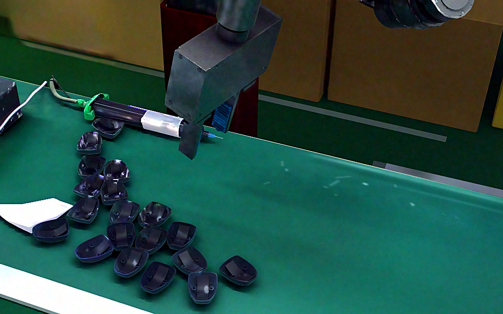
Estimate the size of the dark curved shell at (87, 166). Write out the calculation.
Real size ≈ 3.6 cm
Edge pixels: (78, 164), (102, 170)
Size in the image = √((102 − 78)² + (170 − 164)²) = 25 px
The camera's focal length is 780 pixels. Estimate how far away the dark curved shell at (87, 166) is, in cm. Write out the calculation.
Distance from the camera = focal length × real size ÷ size in the image = 780 × 3.6 ÷ 25 = 112.3 cm
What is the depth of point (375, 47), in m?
2.397
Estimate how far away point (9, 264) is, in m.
0.943
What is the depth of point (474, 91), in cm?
236.2
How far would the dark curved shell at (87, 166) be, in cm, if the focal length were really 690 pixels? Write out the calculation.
Distance from the camera = focal length × real size ÷ size in the image = 690 × 3.6 ÷ 25 = 99.4 cm
